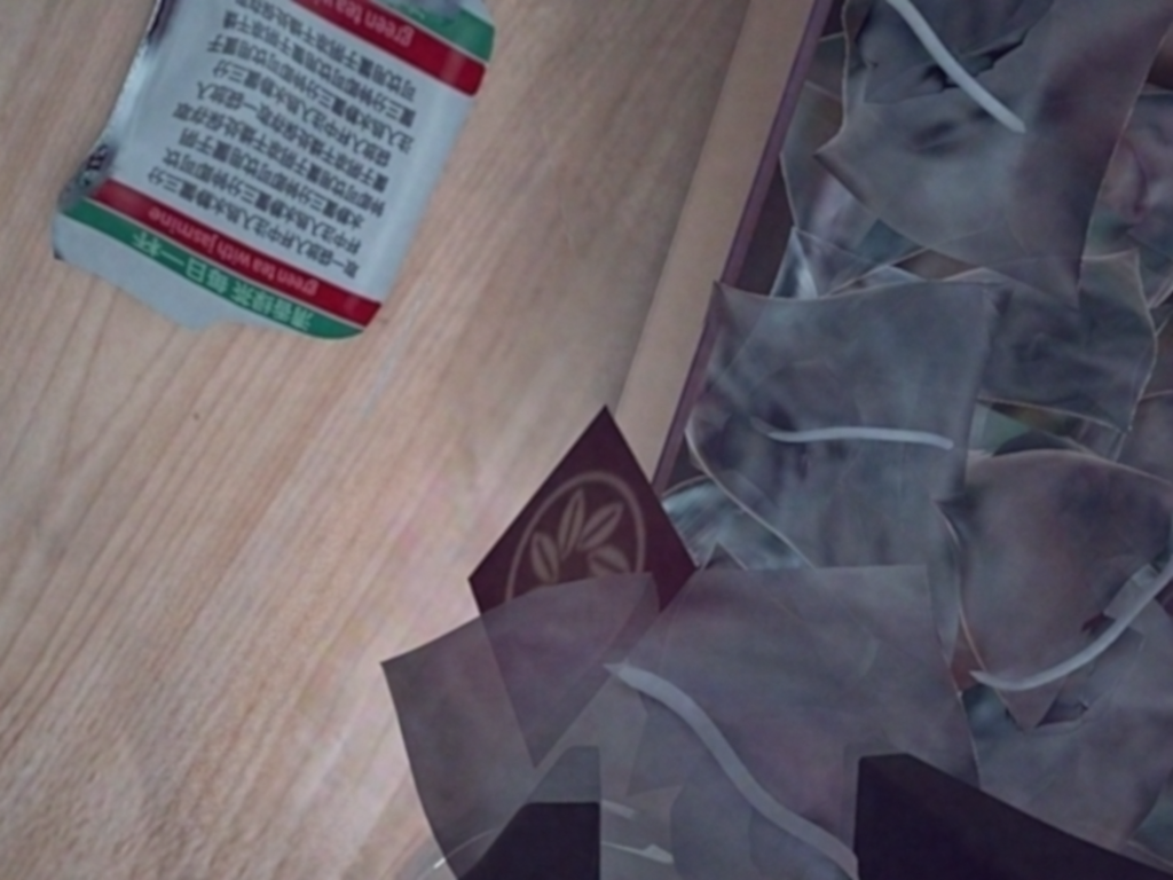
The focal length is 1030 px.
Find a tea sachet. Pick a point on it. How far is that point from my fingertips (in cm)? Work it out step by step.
Where the fingertips would meet: pixel (705, 795), depth ≈ 9.8 cm
Tea sachet: pixel (258, 227), depth ≈ 18.8 cm
Forward = object depth − fingertip depth = 18.8 − 9.8 = 9.0 cm
Right of the fingertips ≈ -7.1 cm
Down from the fingertips ≈ -7.3 cm
Total distance = √(forward² + right² + down²) = √(9.0² + (-7.1)² + (-7.3)²) = 13.6 cm
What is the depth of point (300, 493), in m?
0.21
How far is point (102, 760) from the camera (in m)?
0.23
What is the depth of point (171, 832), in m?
0.23
